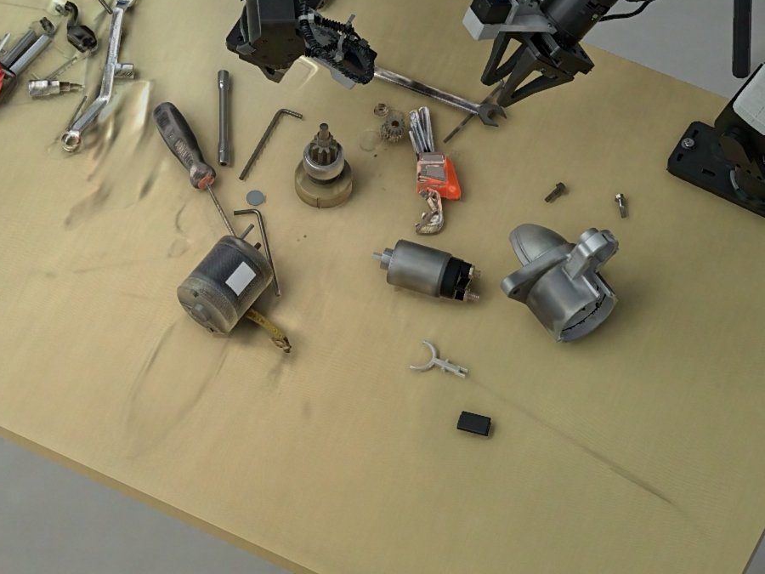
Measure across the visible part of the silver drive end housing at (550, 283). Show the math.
True size ≈ 11.3 cm
Edge pixels: (502, 280), (610, 287)
Apparent size = √((610 − 502)² + (287 − 280)²) = 108 px
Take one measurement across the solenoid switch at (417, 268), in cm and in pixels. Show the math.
True size ≈ 10.6 cm
Edge pixels: (372, 255), (469, 283)
Apparent size = √((469 − 372)² + (283 − 255)²) = 101 px
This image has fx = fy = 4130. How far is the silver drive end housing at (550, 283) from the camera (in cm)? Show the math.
Depth = focal length × true size / apparent size = 4130 × 11.3 / 108 = 432.1 cm
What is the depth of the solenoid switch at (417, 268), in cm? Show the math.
Depth = focal length × true size / apparent size = 4130 × 10.6 / 101 = 433.4 cm
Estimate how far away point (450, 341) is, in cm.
430.0
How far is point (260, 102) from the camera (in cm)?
446.8
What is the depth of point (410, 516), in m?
4.19
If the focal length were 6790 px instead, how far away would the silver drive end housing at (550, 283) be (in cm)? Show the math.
Depth = focal length × true size / apparent size = 6790 × 11.3 / 108 = 710.4 cm
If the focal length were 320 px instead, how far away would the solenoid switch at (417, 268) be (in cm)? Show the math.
Depth = focal length × true size / apparent size = 320 × 10.6 / 101 = 33.6 cm
